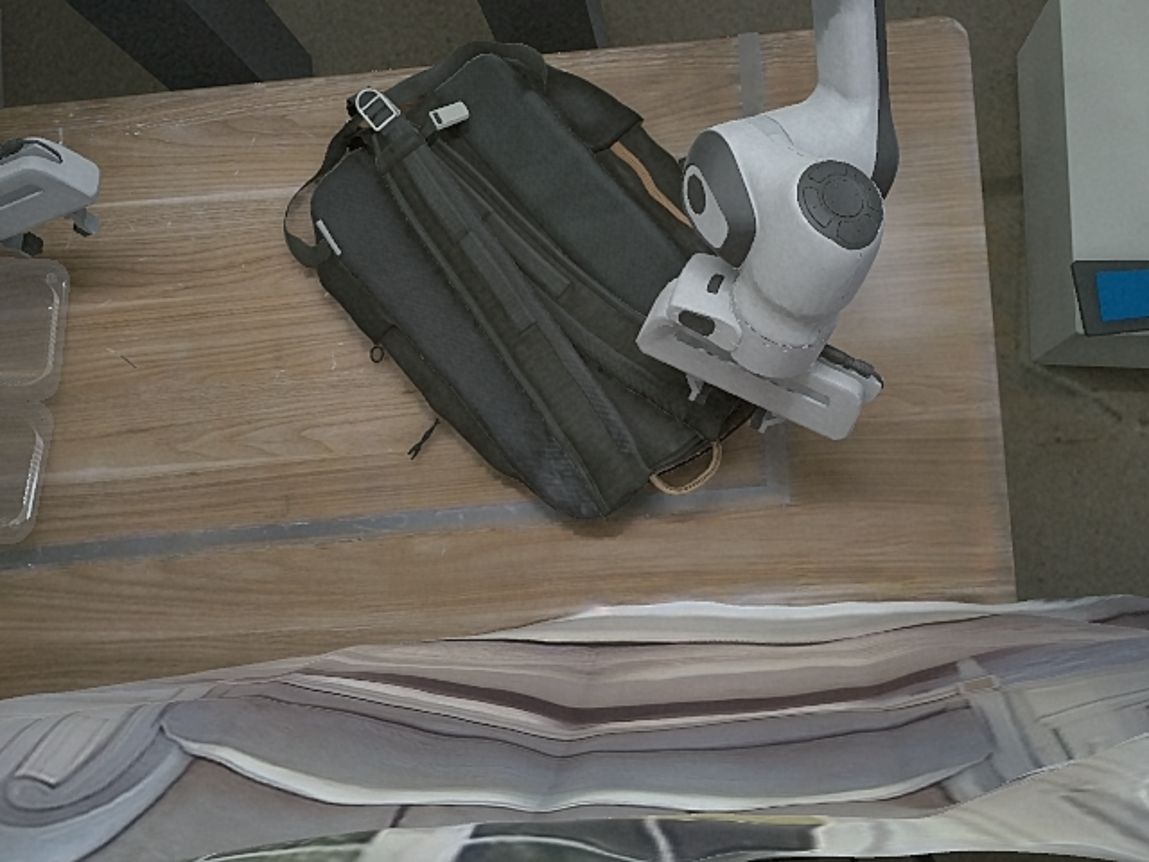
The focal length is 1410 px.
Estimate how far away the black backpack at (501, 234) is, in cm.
134.4
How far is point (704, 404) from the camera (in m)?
1.312
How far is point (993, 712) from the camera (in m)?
0.988
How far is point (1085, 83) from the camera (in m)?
1.949
